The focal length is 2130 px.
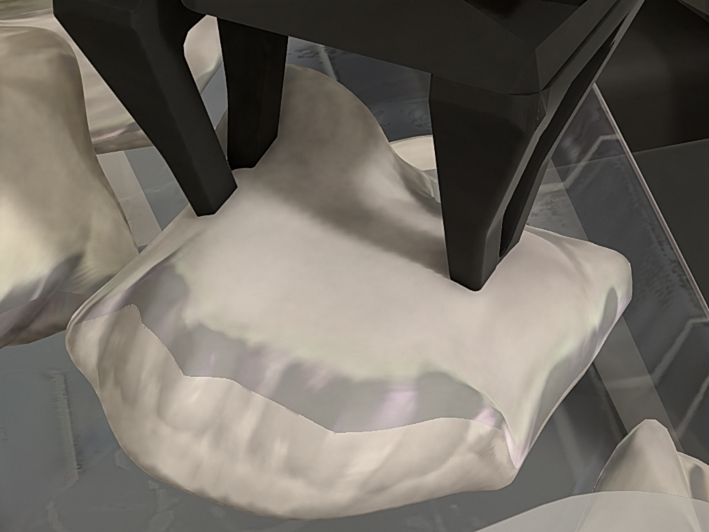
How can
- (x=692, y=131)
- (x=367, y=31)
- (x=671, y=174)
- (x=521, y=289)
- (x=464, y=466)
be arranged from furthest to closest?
(x=692, y=131) → (x=671, y=174) → (x=521, y=289) → (x=464, y=466) → (x=367, y=31)

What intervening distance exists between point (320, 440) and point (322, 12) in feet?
0.260

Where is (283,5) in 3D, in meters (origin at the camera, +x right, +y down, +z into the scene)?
(-0.013, -0.046, 0.376)

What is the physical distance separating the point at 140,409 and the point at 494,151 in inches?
3.42

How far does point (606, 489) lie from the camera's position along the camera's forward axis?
44.3cm

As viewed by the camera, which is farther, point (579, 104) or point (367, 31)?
point (579, 104)

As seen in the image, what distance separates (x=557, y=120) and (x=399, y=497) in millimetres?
80

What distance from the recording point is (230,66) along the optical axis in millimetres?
442

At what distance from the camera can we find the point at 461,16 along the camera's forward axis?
0.363 metres

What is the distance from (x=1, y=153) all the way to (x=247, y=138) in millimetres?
71

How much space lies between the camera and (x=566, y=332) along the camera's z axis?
16.79 inches

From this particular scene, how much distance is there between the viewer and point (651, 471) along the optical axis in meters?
0.440

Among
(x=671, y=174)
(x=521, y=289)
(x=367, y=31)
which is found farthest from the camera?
(x=671, y=174)

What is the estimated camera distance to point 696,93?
65.3cm

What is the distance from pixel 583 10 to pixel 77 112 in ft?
0.572

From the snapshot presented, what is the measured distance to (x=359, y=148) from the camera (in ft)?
1.502

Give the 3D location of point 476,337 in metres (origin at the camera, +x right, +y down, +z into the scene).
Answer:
(0.024, 0.014, 0.414)

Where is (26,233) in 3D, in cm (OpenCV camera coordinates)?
(-7.5, -0.8, 49.0)

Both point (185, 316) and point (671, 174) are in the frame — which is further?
point (671, 174)

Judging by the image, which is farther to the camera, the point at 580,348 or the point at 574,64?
the point at 580,348

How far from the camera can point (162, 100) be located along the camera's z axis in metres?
0.405

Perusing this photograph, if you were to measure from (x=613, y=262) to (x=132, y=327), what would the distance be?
10.9 cm

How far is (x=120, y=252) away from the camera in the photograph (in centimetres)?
50.6
